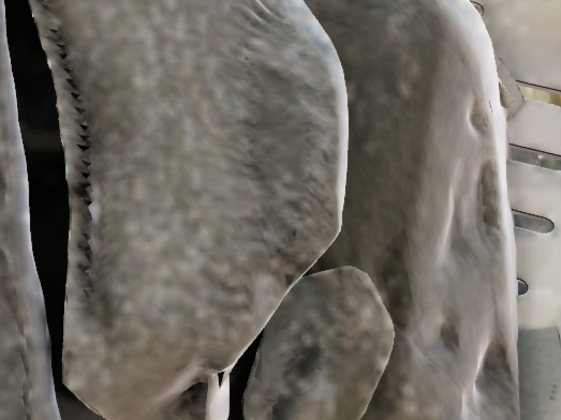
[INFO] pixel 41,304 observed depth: 260mm
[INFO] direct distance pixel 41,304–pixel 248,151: 58mm
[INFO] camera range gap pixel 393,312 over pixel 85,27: 58mm
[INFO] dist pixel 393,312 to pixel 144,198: 104mm
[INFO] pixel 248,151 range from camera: 286mm
